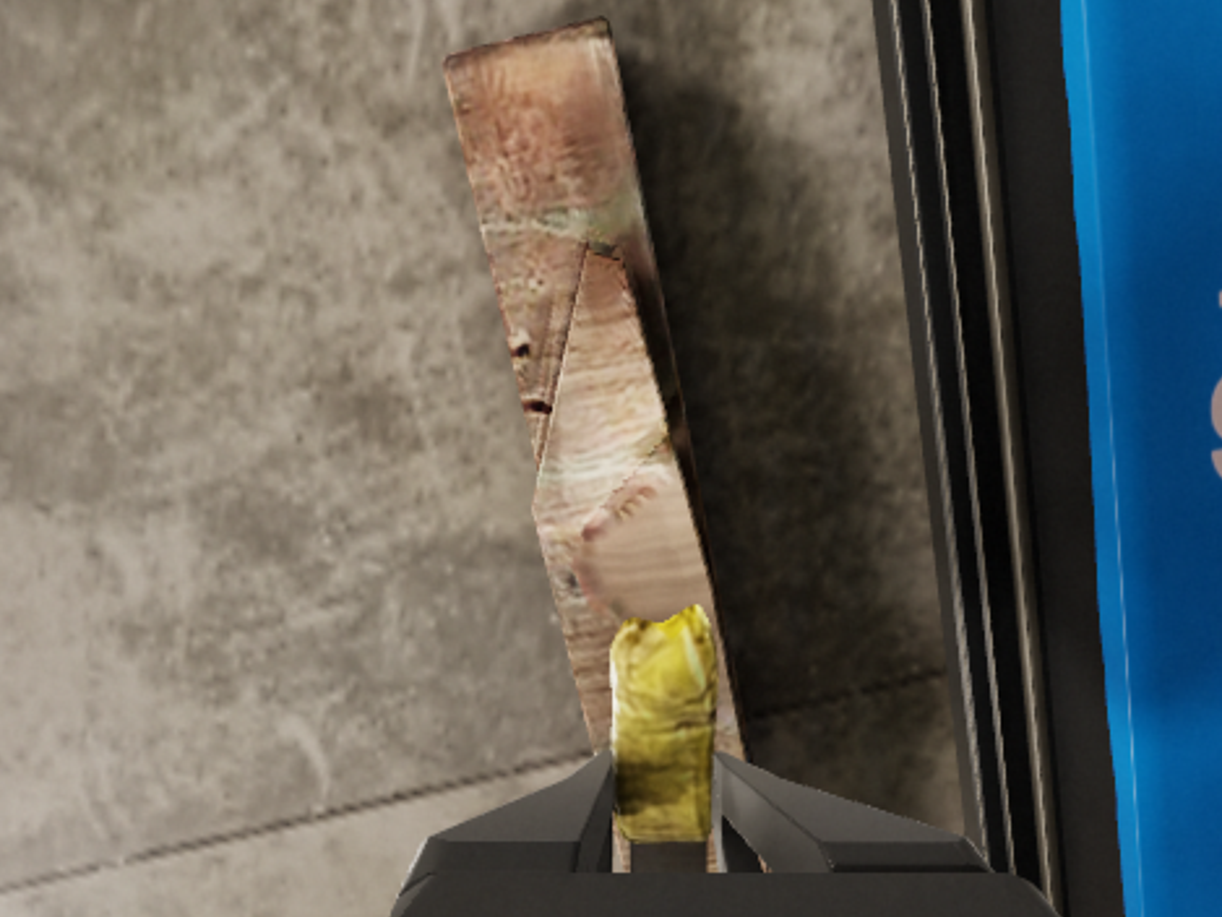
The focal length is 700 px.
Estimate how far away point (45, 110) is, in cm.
18.5
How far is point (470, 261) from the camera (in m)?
0.189
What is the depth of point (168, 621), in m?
0.206
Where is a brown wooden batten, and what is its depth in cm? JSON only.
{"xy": [556, 92], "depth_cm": 16.6}
